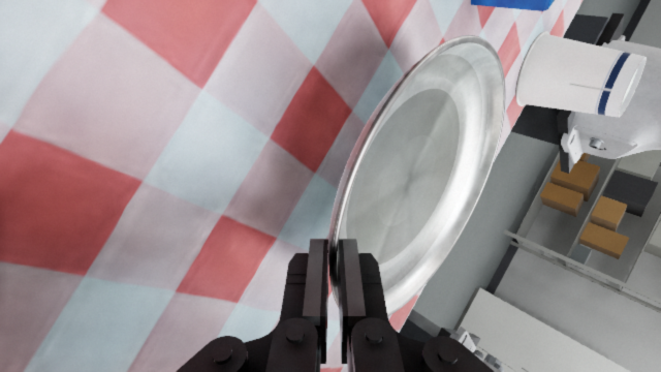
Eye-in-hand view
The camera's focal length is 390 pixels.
Operator: Measure how far the metal plate near (404, 191) and the white paper cup near (598, 70) are from each other. [cm] Digits only.
Robot: 26.0
Operator: Measure how far the spot at pixel (231, 245) and the spot at pixel (101, 205) are from each other. [cm] Digits only.
Robot: 6.4
Operator: Measure how far the spot at pixel (44, 110) and the spot at pixel (498, 124) are from each other. [cm] Digits only.
Robot: 20.4
